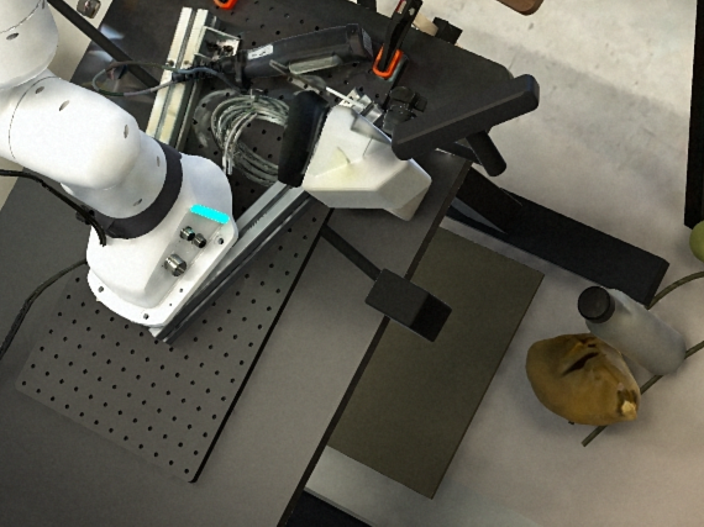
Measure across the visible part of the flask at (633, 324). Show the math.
Physical size ≈ 7.0 cm
Edge pixels: (617, 350), (644, 308)
Apparent size = √((644 - 617)² + (350 - 308)²) = 50 px
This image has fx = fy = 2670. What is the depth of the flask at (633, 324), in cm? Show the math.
Depth = focal length × physical size / apparent size = 2670 × 7.0 / 50 = 373.8 cm
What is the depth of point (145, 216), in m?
3.229
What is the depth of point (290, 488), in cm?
324.7
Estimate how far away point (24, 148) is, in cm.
303.2
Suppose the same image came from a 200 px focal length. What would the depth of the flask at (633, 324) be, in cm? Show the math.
Depth = focal length × physical size / apparent size = 200 × 7.0 / 50 = 28.0 cm
